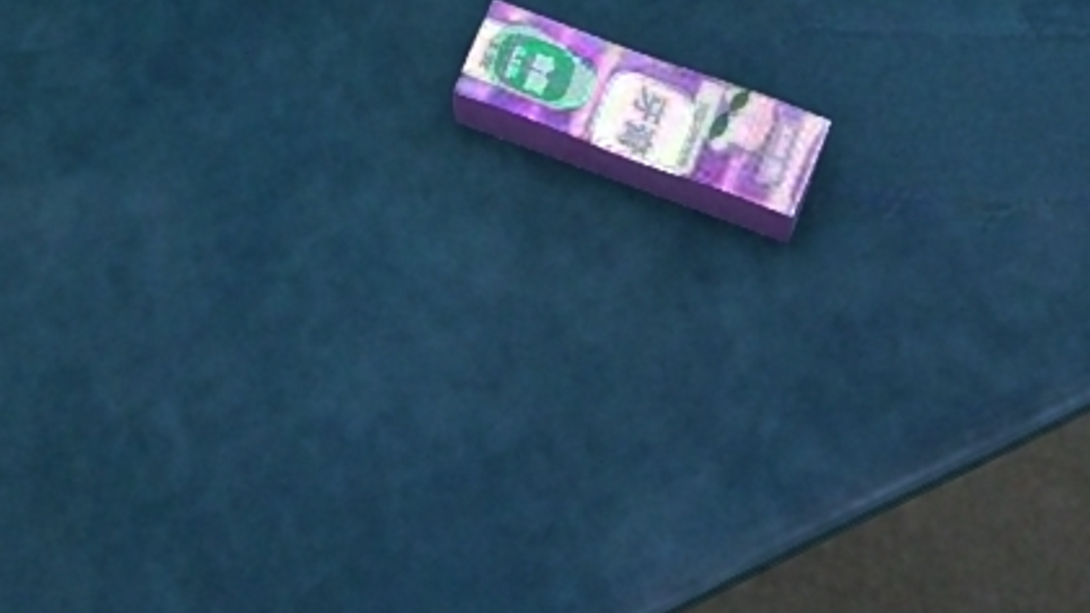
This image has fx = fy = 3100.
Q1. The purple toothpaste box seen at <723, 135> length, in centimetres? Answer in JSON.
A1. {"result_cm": 18}

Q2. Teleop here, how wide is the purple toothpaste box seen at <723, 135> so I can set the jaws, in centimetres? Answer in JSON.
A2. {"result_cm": 7}

